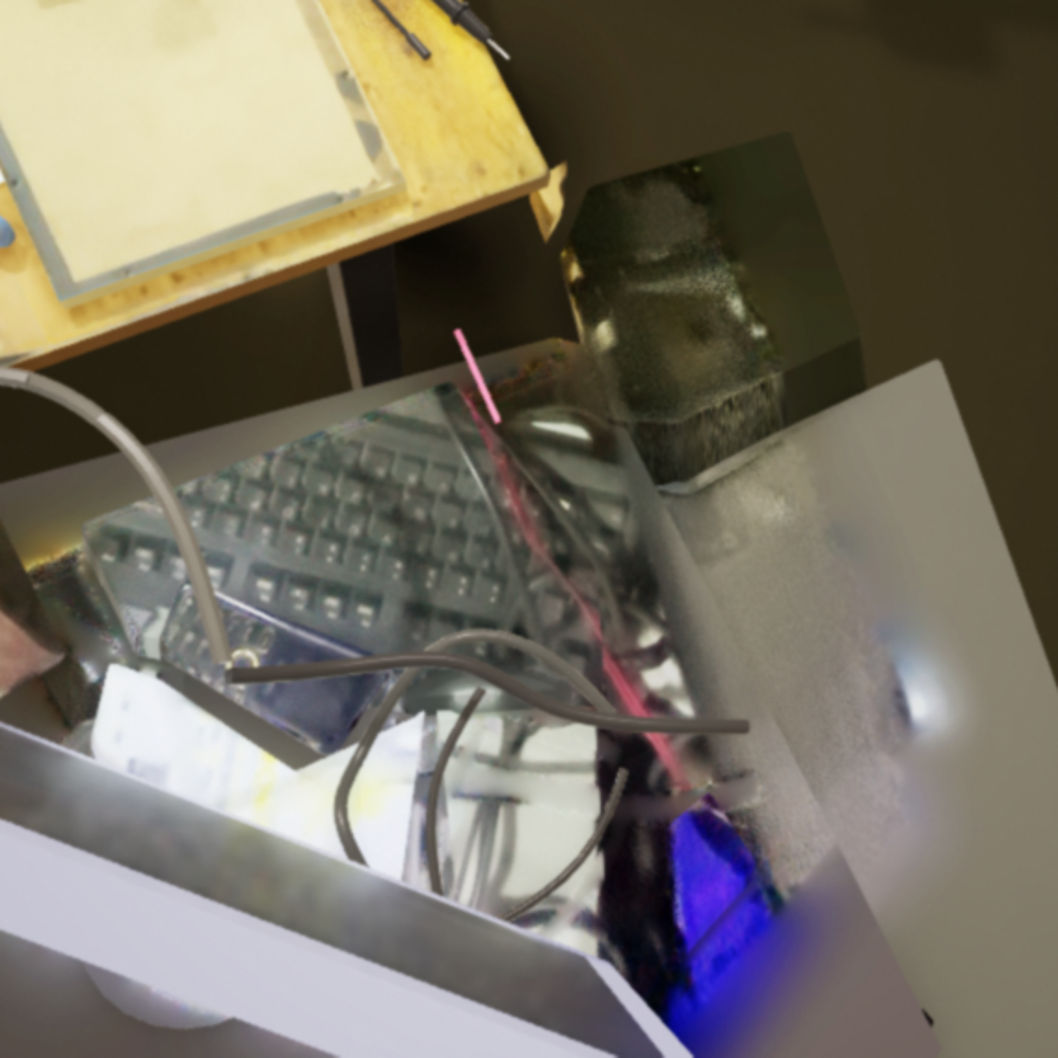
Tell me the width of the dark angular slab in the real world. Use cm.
18.3 cm
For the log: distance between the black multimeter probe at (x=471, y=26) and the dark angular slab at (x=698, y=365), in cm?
24.2 cm
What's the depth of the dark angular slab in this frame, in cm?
77.9 cm
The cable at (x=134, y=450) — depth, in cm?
59.9 cm
